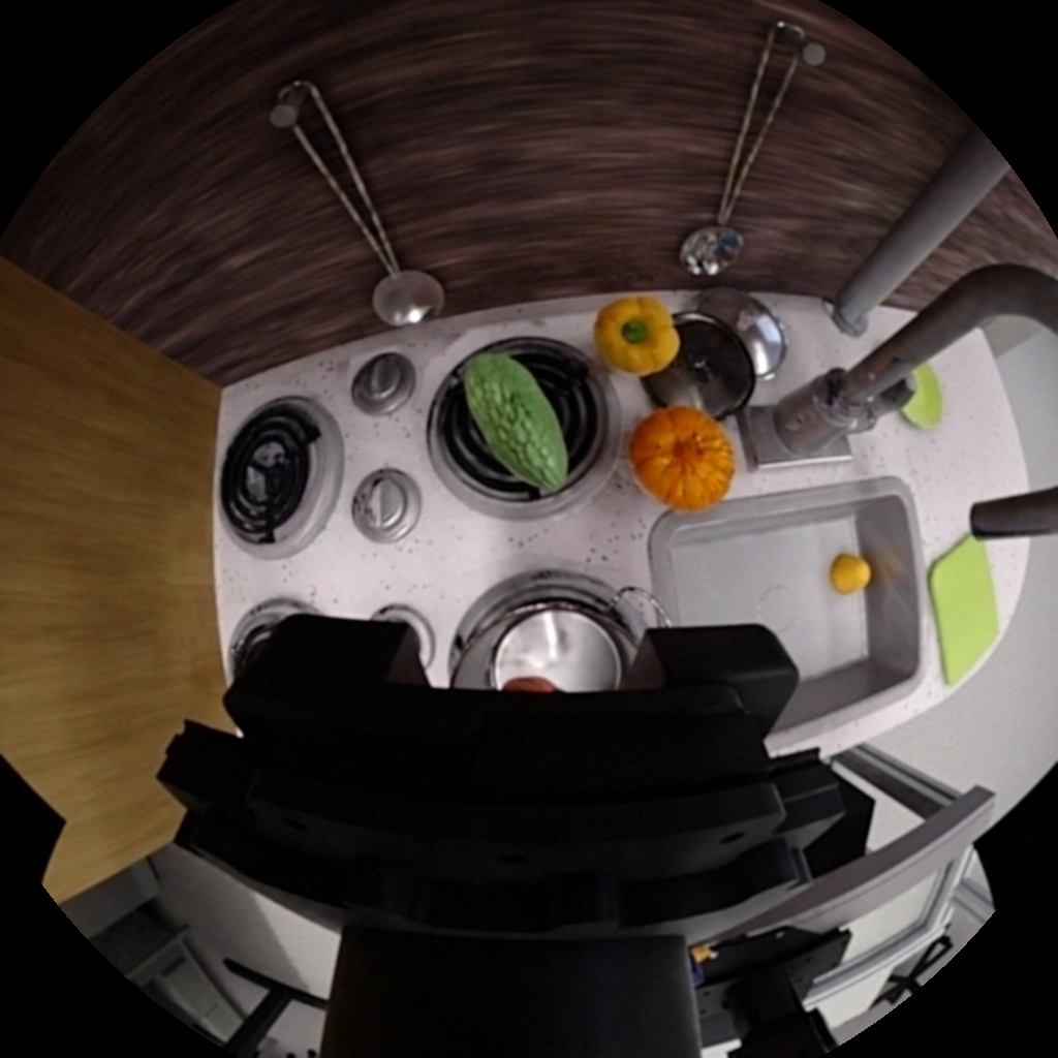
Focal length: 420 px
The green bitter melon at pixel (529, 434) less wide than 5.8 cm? Yes.
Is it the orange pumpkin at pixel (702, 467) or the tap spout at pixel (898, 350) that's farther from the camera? orange pumpkin
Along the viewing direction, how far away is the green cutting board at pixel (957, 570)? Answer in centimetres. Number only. 22.2
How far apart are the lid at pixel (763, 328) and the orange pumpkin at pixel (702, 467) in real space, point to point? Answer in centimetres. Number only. 15.0
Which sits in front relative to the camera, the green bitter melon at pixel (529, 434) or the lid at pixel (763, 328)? green bitter melon
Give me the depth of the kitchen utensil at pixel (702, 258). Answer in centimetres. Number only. 22.4
